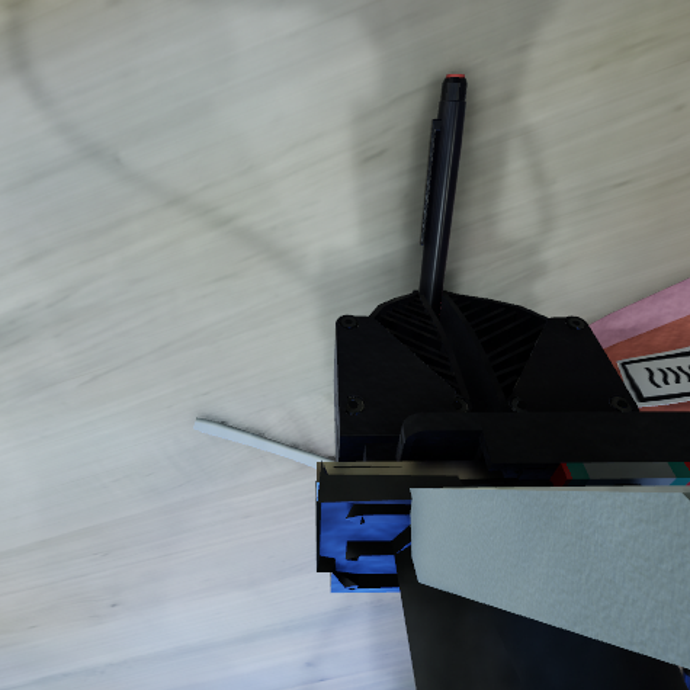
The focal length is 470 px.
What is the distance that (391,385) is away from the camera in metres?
0.140

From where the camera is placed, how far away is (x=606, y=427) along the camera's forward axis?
0.114m

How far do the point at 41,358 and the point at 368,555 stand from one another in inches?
7.57

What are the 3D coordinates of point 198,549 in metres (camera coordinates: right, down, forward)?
(-0.094, 0.132, 0.295)

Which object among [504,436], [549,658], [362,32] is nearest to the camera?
[549,658]

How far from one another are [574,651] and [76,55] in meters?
0.227

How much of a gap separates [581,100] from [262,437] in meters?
0.208

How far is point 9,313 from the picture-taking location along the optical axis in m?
0.215

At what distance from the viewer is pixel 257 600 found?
32.3cm

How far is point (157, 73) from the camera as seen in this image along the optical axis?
0.574 feet

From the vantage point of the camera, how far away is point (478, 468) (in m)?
0.112

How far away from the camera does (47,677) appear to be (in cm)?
35.7

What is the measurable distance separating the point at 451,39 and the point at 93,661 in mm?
457

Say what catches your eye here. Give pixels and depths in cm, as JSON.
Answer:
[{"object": "black pen", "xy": [433, 249], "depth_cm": 19.5}]

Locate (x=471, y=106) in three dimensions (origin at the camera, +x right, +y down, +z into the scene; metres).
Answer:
(0.048, -0.091, 0.185)

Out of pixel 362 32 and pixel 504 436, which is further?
pixel 362 32

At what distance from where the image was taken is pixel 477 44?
0.578 feet

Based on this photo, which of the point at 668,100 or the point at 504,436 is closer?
the point at 504,436
